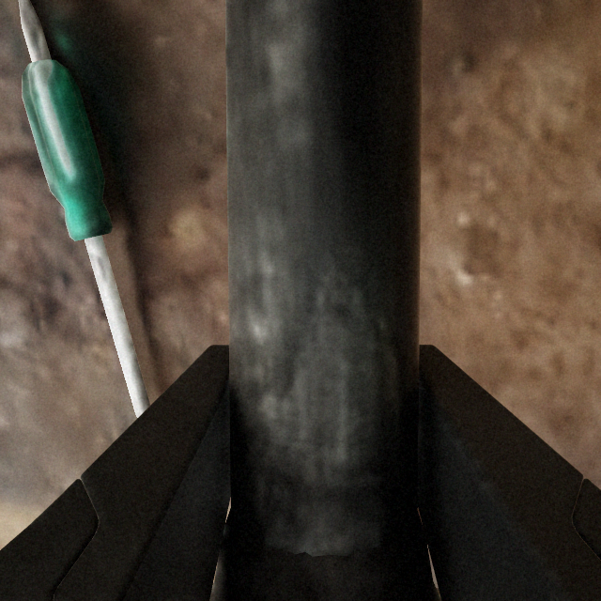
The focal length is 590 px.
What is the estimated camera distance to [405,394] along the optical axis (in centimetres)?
7.5

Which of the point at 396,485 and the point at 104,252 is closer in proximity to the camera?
the point at 396,485

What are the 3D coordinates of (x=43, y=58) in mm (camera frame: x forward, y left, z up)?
(201, 87, 82)

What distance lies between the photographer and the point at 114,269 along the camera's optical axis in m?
0.227

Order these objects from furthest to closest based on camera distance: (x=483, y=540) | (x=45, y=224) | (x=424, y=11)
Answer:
1. (x=45, y=224)
2. (x=424, y=11)
3. (x=483, y=540)

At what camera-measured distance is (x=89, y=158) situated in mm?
205

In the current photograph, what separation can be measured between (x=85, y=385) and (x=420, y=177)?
19.5 cm

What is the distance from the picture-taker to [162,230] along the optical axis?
0.730ft

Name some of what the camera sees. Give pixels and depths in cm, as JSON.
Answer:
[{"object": "green screwdriver", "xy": [78, 196], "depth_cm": 20.5}]

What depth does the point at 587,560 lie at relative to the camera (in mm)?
51

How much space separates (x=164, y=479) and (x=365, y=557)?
28mm

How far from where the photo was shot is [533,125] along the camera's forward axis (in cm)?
20.6

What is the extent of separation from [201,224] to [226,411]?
0.150 meters

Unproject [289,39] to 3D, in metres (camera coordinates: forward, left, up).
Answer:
(0.068, 0.001, 0.030)

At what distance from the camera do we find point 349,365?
71 mm

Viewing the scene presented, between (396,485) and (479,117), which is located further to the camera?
(479,117)

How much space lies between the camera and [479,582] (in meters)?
0.065

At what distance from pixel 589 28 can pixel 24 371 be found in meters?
0.243
